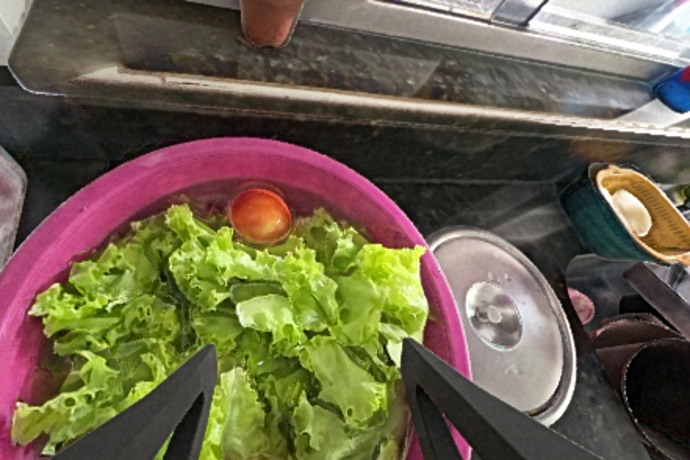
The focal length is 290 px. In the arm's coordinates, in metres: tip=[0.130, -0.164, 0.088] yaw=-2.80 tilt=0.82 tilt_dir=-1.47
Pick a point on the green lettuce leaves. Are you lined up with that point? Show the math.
Green lettuce leaves: pixel (260, 310)
Where the gripper would land, going straight down: (268, 354)
Offset right in the image ≈ -0.008 m
Offset up in the image ≈ 0.026 m
Image right, in the arm's axes = (cos(yaw), sin(yaw)) = (cos(-2.80), sin(-2.80)) = (-0.942, -0.335)
Image up, in the arm's axes = (-sin(yaw), cos(yaw)) = (0.335, -0.942)
Move = offset right × image right + offset up × image up = -0.008 × (-0.942, -0.335) + 0.026 × (0.335, -0.942) = (0.016, -0.022) m
Target = tip + move = (0.130, -0.164) + (0.016, -0.022) = (0.146, -0.186) m
Length of the move = √(0.016² + (-0.022)²) = 0.027 m
Lined up (within 0.02 m)? 0.027 ≥ 0.02, so no
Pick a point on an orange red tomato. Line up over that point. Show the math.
Orange red tomato: pixel (265, 224)
Where the gripper would land, going straight down: (268, 354)
Offset right in the image ≈ -0.008 m
Offset up in the image ≈ 0.095 m
Image right, in the arm's axes = (cos(yaw), sin(yaw)) = (cos(-2.80), sin(-2.80)) = (-0.942, -0.335)
Image up, in the arm's axes = (-sin(yaw), cos(yaw)) = (0.335, -0.942)
Move = offset right × image right + offset up × image up = -0.008 × (-0.942, -0.335) + 0.095 × (0.335, -0.942) = (0.039, -0.087) m
Target = tip + move = (0.130, -0.164) + (0.039, -0.087) = (0.169, -0.251) m
Length of the move = √(0.039² + (-0.087)²) = 0.095 m
Lined up before the move (within 0.02 m)? 0.095 ≥ 0.02, so no
